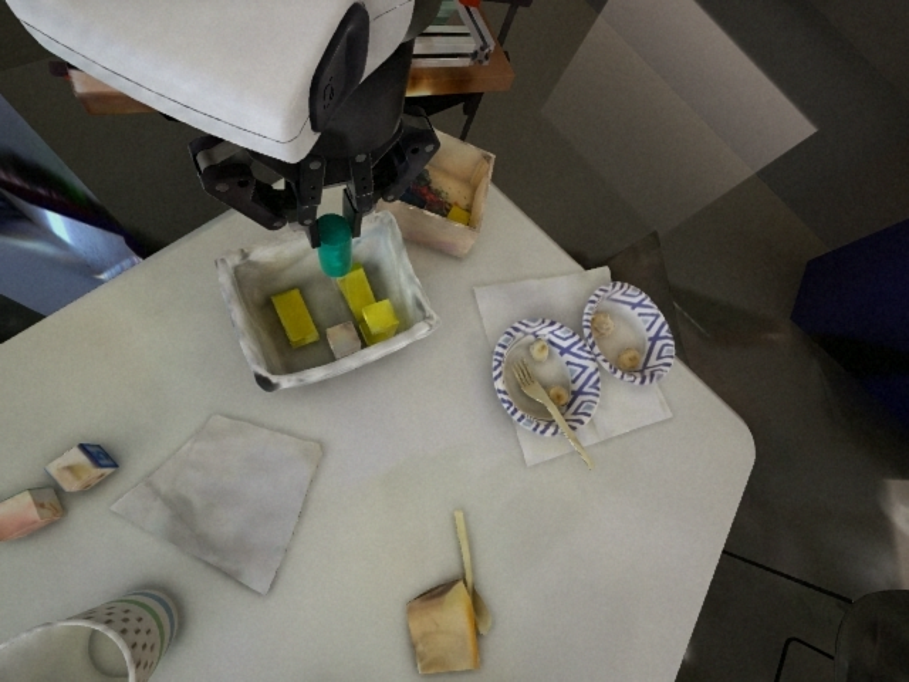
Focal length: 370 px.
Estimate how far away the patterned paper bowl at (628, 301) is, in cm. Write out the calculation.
Physical span ≈ 15.0 cm
Edge pixels: (590, 296), (667, 373)
Apparent span = √((667 − 590)² + (373 − 296)²) = 109 px
Depth = focal length × physical span ÷ apparent span = 370 × 15.0 ÷ 109 = 50.9 cm
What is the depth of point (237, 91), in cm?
8.2
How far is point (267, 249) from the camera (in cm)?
34.9
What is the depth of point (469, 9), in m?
0.602
